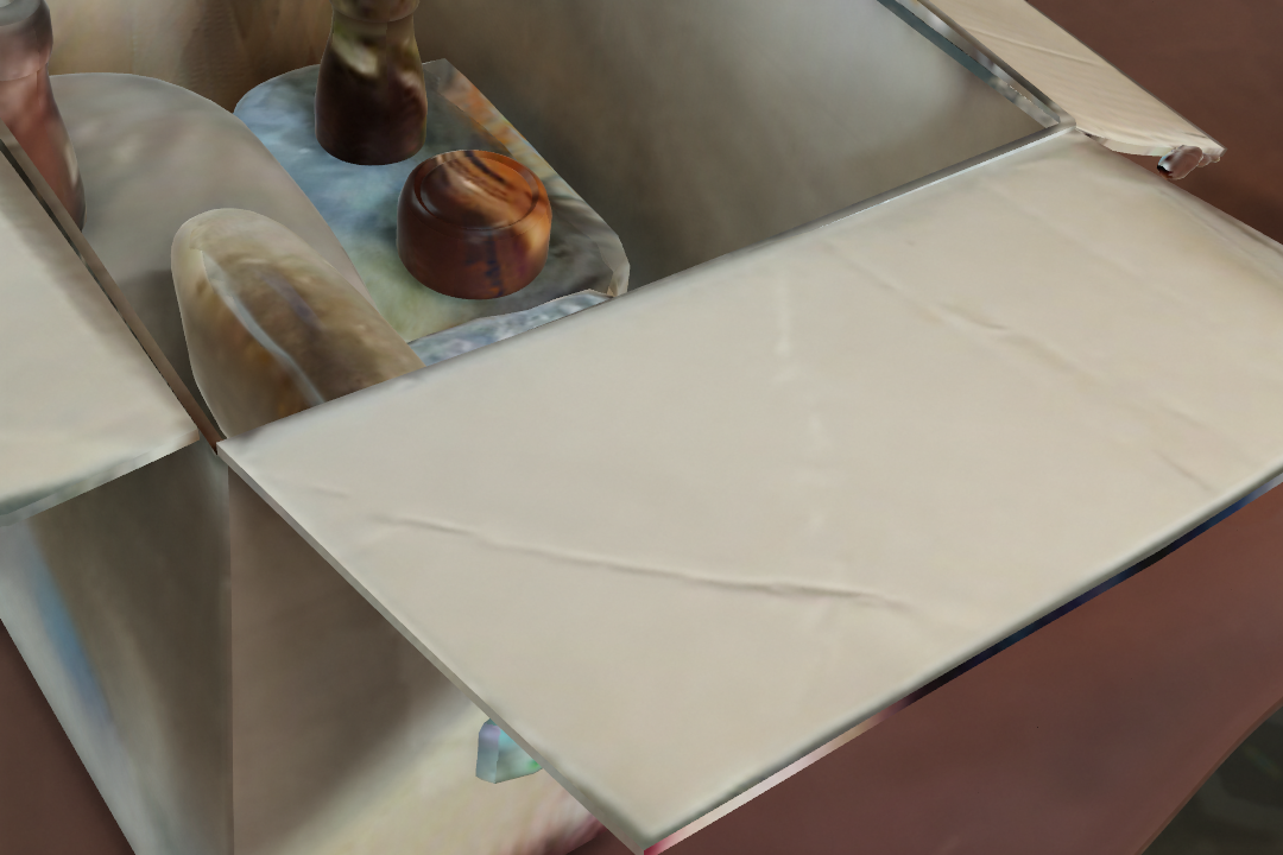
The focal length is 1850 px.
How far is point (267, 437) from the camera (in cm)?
47.5
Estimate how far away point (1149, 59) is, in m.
1.235
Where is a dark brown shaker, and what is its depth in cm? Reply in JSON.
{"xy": [354, 121], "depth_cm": 84.4}
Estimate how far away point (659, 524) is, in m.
0.463
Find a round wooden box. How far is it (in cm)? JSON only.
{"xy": [454, 197], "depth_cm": 80.1}
